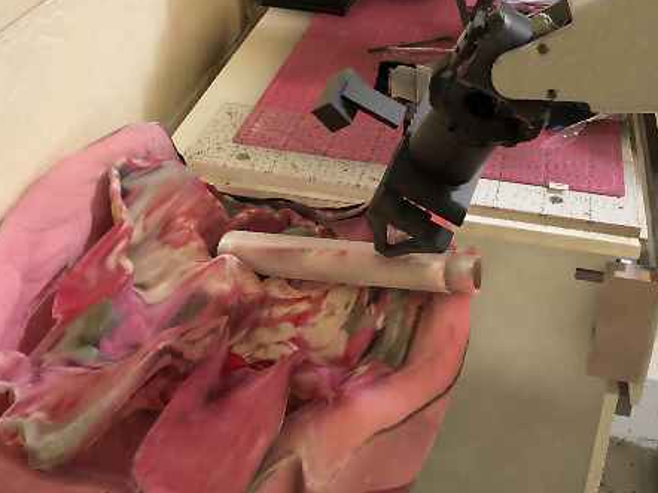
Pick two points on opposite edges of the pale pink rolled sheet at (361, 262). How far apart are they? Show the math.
Real size ≈ 24.7 cm
Endpoints: (217, 249), (482, 274)
Size in the image = √((482 − 217)² + (274 − 249)²) = 266 px
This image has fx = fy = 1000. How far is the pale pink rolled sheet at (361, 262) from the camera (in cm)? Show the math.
Distance from the camera = focal length × real size ÷ size in the image = 1000 × 24.7 ÷ 266 = 92.9 cm
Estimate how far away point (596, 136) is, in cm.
122.4
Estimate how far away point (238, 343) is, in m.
0.869
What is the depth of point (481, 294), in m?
1.144
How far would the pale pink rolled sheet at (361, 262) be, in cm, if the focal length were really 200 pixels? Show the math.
Distance from the camera = focal length × real size ÷ size in the image = 200 × 24.7 ÷ 266 = 18.6 cm
